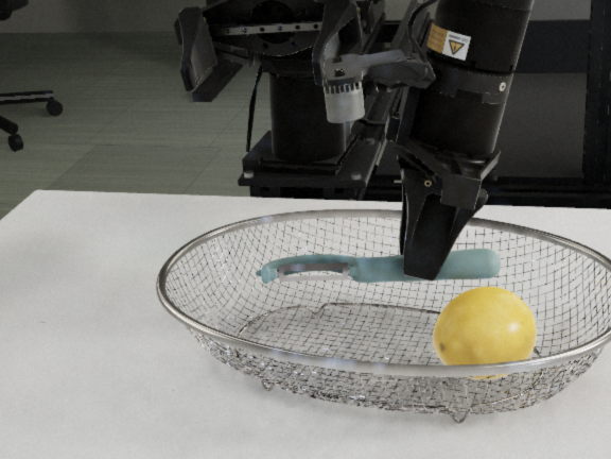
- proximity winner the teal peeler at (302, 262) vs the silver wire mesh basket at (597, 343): silver wire mesh basket
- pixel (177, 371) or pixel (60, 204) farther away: pixel (60, 204)
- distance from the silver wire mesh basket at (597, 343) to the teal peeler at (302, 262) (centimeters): 22.2
